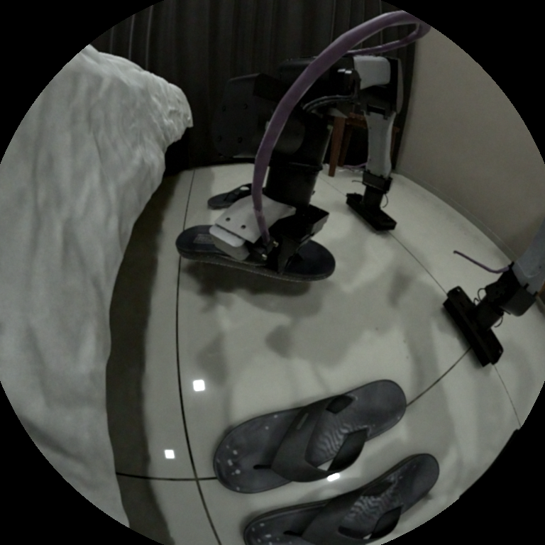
Find which of the surface at (368, 104) and the textured black flip flop seen at (278, 443) lies farther from the camera.

the surface at (368, 104)

How far into the scene is the surface at (111, 382), counting from the camera?

212 millimetres

Say the depth of the surface at (347, 163).

1254 millimetres

What's the distance from my viewpoint to the surface at (122, 367)?

235 millimetres

